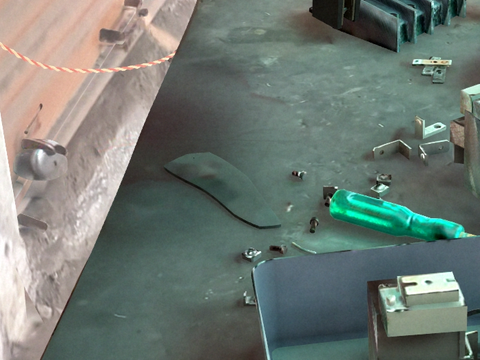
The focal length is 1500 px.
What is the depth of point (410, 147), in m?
1.028
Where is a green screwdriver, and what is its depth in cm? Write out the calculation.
Position in the image: (349, 207)
Edges: (398, 236), (406, 207)
Span in the image = sqrt((406 - 398)**2 + (236 - 207)**2) = 30 px
True span ~ 1.9 cm
Depth = focal length * true span / span in the image = 1500 * 1.9 / 30 = 95.0 cm
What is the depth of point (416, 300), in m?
0.764
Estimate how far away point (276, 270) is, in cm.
84.0
